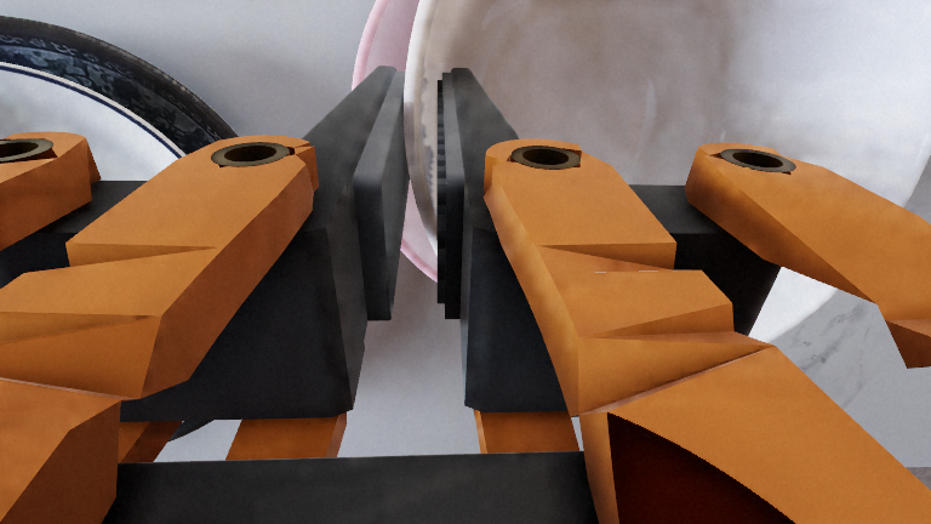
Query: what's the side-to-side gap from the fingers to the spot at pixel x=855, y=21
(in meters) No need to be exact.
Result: right: 0.10
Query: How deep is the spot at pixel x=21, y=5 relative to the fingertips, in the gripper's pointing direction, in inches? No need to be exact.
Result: 5
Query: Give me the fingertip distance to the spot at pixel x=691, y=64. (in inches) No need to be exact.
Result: 3
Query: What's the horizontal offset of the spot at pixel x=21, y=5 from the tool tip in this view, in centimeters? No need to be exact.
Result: left: 17
